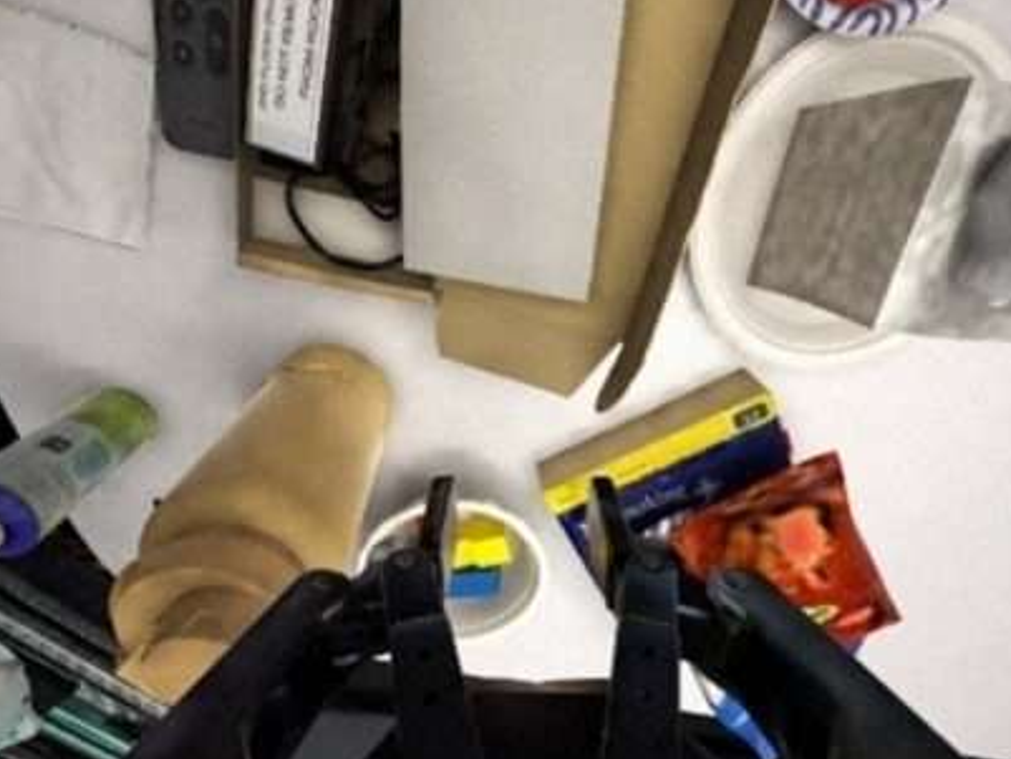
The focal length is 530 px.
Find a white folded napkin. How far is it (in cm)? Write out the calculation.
Location: (39, 114)
Opposite edges: (12, 216), (62, 22)
Span in pixels = √((62 − 12)² + (216 − 22)²) = 200 px
Physical span ≈ 12.0 cm
Distance = focal length × physical span / span in pixels = 530 × 12.0 / 200 = 31.8 cm
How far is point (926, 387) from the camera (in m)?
0.450
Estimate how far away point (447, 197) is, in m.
0.309
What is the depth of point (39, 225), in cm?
34.9
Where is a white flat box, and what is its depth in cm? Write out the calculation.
Location: (523, 107)
Opposite edges: (401, 141), (609, 141)
Span in pixels = 609 − 401 = 208 px
Physical span ≈ 11.8 cm
Distance = focal length × physical span / span in pixels = 530 × 11.8 / 208 = 30.1 cm
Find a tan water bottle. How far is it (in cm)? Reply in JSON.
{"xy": [298, 503], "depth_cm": 23.4}
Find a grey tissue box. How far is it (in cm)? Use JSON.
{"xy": [858, 248], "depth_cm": 29.0}
